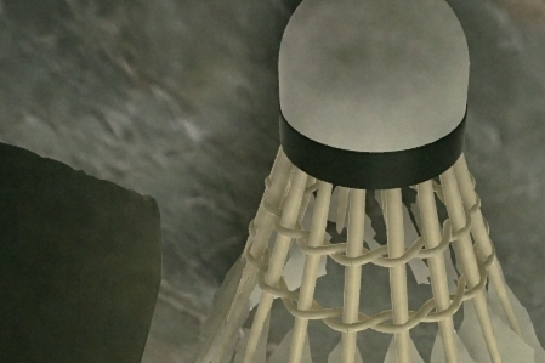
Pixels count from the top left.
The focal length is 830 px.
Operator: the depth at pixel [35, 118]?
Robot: About 138 mm.
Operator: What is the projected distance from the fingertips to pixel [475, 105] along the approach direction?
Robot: About 30 mm.
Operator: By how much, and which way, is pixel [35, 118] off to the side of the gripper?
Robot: 57 mm to the left.
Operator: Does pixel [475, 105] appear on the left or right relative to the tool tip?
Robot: Right.
